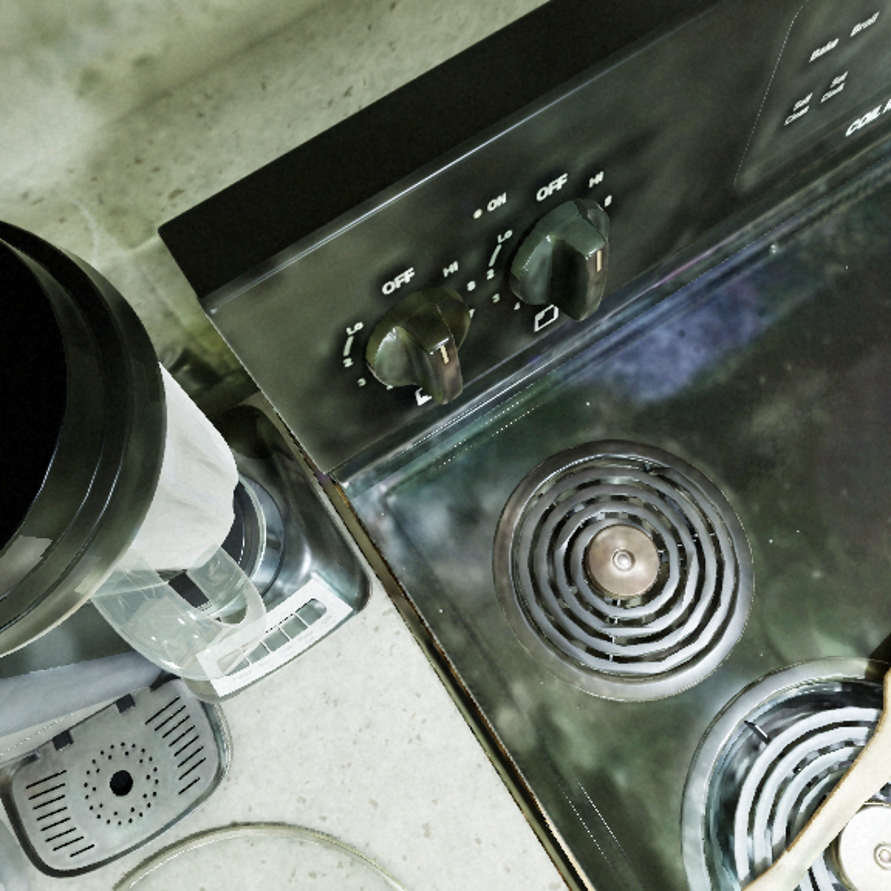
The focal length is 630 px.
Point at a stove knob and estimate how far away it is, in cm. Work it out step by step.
Location: (580, 248)
Edge pixels: (548, 303), (586, 199)
Span in the image = sqrt((586 - 548)^2 + (303 - 199)^2) = 111 px
Physical span: about 4.8 cm
Distance = focal length * physical span / span in the image = 630 * 4.8 / 111 = 27.2 cm
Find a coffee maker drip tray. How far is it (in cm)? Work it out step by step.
Location: (81, 789)
Edge pixels: (26, 831), (210, 723)
Span in the image = sqrt((210 - 26)^2 + (831 - 723)^2) = 213 px
Physical span: about 15.2 cm
Distance = focal length * physical span / span in the image = 630 * 15.2 / 213 = 45.0 cm
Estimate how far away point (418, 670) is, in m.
0.498
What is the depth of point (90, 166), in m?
0.266
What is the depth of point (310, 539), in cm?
43.5
